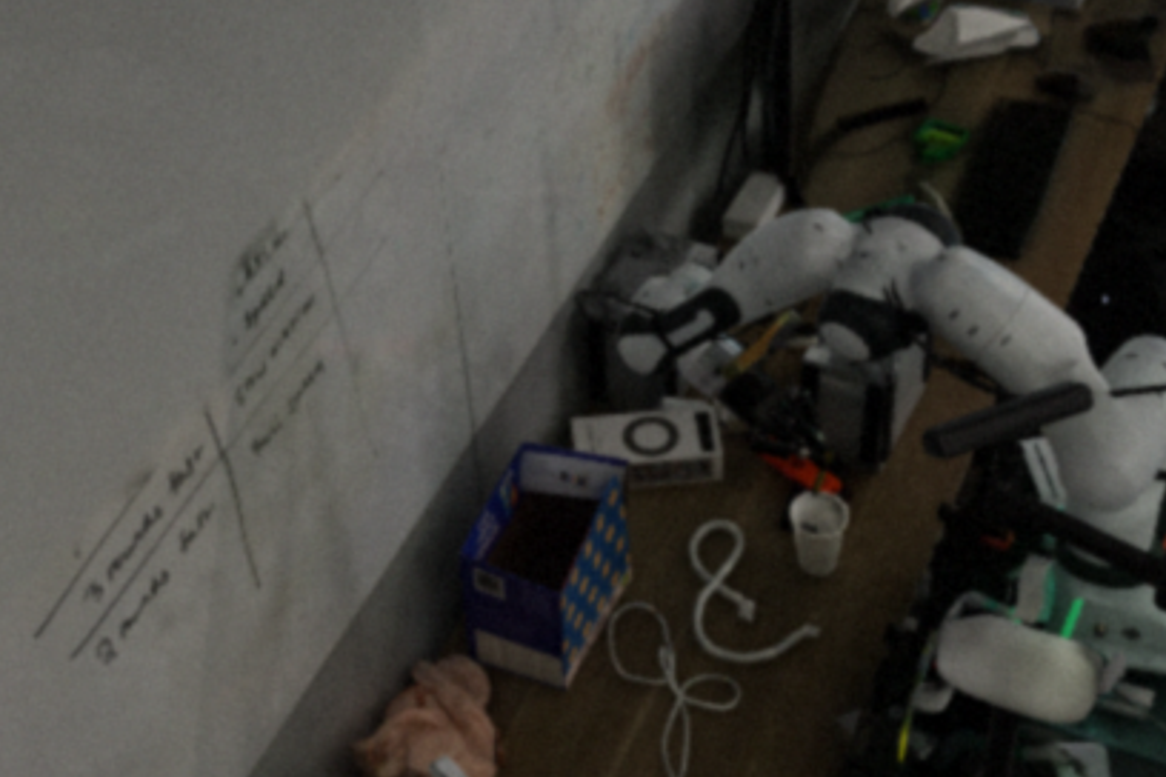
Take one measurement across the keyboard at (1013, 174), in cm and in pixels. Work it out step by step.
True size ≈ 14.2 cm
Endpoints: (977, 160), (1048, 189)
Apparent size = √((1048 - 977)² + (189 - 160)²) = 77 px
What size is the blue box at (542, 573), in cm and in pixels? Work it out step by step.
True size ≈ 34.1 cm
Endpoints: (509, 673), (583, 451)
Apparent size = √((583 - 509)² + (673 - 451)²) = 234 px
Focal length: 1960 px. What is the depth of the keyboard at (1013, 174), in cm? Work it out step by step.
Depth = focal length · true size / apparent size = 1960 · 14.2 / 77 = 361.5 cm
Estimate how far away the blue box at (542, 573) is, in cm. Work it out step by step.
Depth = focal length · true size / apparent size = 1960 · 34.1 / 234 = 285.6 cm
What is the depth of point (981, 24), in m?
3.744
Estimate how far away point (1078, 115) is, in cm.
367.8
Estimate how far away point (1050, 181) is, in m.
3.525
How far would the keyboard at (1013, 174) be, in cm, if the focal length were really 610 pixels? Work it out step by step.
Depth = focal length · true size / apparent size = 610 · 14.2 / 77 = 112.5 cm
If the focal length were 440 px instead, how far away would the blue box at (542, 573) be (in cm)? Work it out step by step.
Depth = focal length · true size / apparent size = 440 · 34.1 / 234 = 64.1 cm
